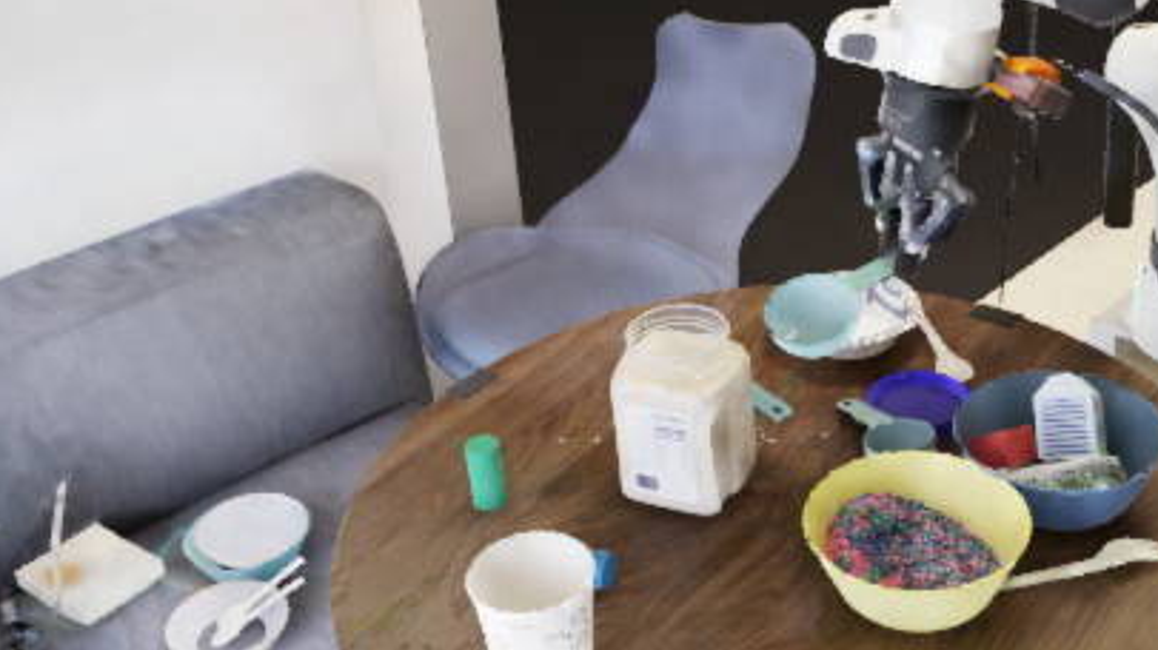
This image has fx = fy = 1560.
Guess how far the teal utensil at (825, 300) is from the lens. I need it in meters. Tell me briefly.
=> The depth is 1.33 m.
What's the yellow bowl at (988, 500)'s width? I need it in meters. Tell me briefly.
=> Best guess: 0.17 m.
Give an estimate of the overall length of the clear container at (660, 434). I need it in meters. Tell me briefly.
=> Looks like 0.18 m.
Determine the physical width of the clear container at (660, 434). I need it in meters. Tell me briefly.
=> Something like 0.12 m.
